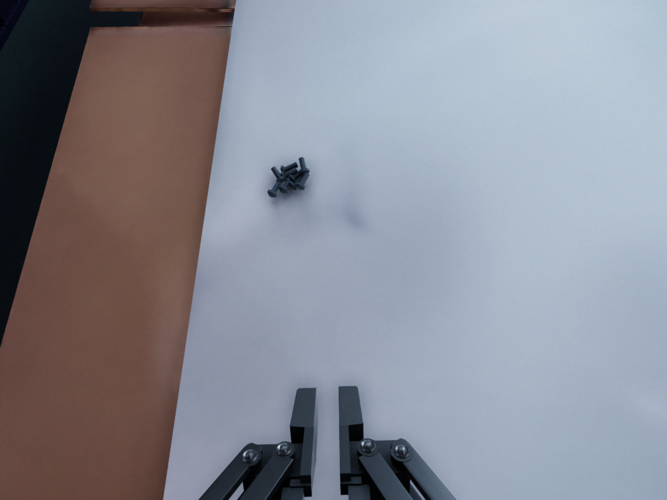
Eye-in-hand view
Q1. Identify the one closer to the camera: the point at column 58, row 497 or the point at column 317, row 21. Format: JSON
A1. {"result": "point at column 58, row 497"}

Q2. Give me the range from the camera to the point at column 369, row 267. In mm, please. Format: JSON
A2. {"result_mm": 184}

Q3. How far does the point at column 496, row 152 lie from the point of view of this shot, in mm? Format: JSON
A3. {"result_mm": 207}

